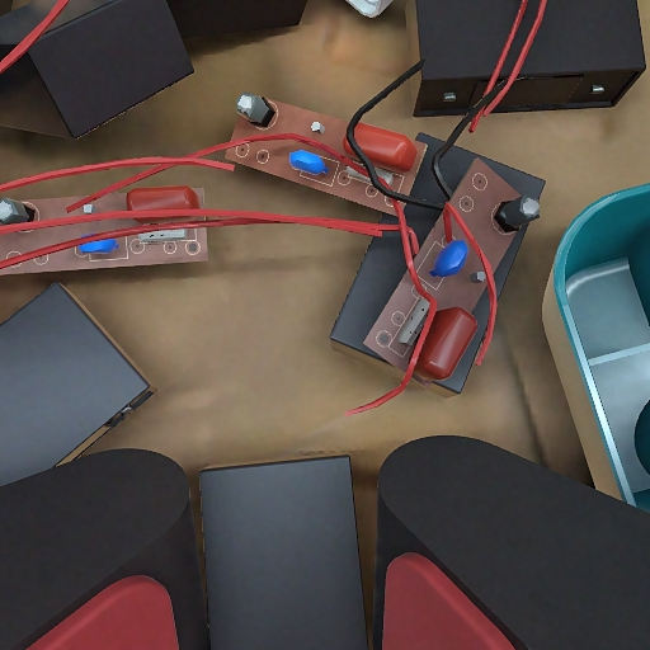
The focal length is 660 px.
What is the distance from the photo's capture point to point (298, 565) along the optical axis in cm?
12.0

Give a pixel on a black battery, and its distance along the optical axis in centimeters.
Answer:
[271, 516], 12.1 centimeters

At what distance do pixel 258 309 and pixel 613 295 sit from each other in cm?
7.9

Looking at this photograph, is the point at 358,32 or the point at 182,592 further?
the point at 358,32

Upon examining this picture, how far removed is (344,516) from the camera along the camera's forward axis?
122 mm

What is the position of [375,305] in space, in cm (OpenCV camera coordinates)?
(1.0, -0.4, 13.2)

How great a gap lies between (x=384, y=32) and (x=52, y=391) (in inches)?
4.43

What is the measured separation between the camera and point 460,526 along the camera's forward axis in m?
0.097

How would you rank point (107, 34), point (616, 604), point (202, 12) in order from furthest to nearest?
point (202, 12) → point (107, 34) → point (616, 604)

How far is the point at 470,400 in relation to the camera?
0.481 ft

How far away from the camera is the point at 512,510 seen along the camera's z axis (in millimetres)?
100

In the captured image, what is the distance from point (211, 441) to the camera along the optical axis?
146mm

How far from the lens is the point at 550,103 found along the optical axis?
0.505ft

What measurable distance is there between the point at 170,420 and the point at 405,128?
87mm

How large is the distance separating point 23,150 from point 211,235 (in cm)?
5.0

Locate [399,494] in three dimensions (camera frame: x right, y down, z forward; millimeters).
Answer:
(12, 26, 103)

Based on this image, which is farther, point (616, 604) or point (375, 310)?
point (375, 310)

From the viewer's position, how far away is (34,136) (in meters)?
0.159
